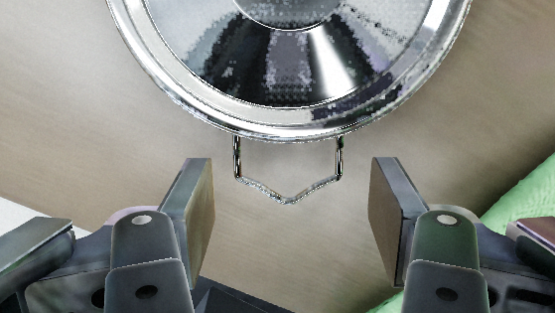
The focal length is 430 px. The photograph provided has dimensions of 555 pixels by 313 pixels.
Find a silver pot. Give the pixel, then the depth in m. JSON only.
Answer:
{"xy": [235, 155], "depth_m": 0.140}

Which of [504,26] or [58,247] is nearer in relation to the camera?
[58,247]

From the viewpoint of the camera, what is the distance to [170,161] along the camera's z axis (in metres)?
0.168

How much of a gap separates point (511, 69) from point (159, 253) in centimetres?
13.6

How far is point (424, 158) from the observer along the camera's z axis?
165mm

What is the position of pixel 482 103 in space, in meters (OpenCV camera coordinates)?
(0.075, -0.019, 0.157)

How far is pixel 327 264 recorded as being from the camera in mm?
184

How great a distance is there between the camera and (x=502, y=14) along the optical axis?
0.476ft

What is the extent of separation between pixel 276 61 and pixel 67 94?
8.4 centimetres

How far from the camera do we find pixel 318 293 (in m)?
0.190

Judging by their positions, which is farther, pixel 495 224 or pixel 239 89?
pixel 495 224

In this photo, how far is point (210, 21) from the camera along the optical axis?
118 mm

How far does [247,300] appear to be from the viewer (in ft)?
2.865

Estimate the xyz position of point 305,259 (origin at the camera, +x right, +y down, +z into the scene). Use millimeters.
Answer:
(12, 44, 183)

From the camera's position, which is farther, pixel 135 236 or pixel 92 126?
pixel 92 126

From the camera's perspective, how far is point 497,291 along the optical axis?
8.6 centimetres

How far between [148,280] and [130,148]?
0.109 m

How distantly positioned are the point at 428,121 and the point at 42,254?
13.0 centimetres
